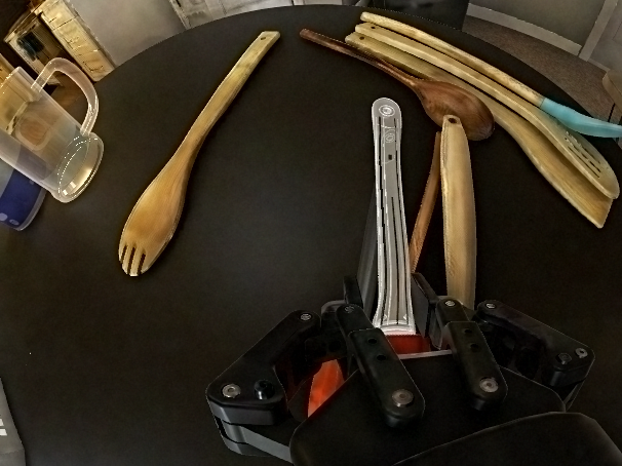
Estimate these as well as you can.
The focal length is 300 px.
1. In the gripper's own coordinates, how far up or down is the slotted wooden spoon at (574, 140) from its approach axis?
up by 104 mm
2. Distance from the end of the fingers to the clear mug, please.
340 mm
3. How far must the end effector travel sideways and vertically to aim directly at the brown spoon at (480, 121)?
right by 89 mm; up by 107 mm
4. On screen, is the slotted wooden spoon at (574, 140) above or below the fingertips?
above
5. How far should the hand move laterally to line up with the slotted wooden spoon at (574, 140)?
right by 185 mm
